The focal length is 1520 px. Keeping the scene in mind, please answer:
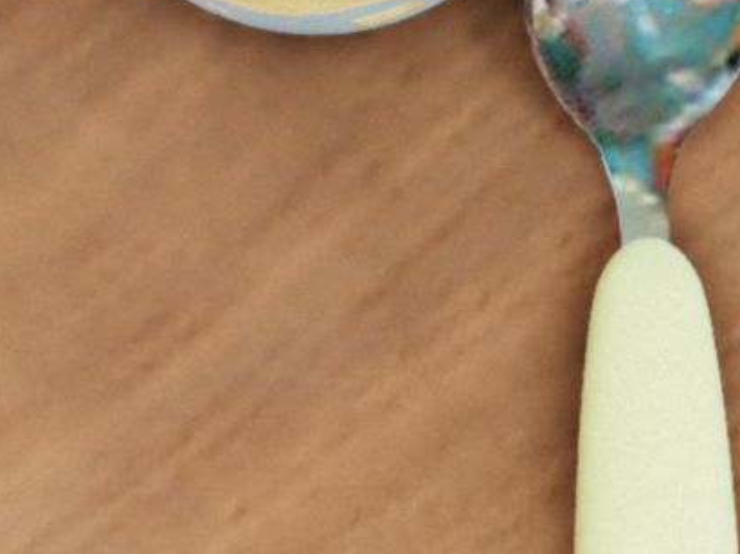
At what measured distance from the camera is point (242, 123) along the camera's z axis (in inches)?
7.97

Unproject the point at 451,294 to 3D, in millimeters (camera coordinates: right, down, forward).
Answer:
(11, 2, 202)

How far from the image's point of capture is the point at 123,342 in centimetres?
20.3

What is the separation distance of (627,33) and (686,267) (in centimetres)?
3.2

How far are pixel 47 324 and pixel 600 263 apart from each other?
0.241 feet

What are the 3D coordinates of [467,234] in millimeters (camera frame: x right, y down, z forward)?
(13, -6, 202)

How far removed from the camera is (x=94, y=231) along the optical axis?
0.665 feet

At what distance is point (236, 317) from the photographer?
0.202 meters

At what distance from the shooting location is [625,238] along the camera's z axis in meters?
0.196

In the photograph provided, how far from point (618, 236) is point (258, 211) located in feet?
0.158

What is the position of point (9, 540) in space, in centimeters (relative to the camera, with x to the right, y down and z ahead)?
(-4.7, 3.5, 20.3)

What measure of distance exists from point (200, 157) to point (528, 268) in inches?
1.80

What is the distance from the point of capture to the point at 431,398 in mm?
202

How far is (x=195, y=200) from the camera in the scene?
7.97 inches

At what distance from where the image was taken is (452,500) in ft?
0.662

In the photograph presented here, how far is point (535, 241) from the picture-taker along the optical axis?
7.94 inches

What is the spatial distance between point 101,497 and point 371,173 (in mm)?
56

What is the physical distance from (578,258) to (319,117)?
0.039 metres
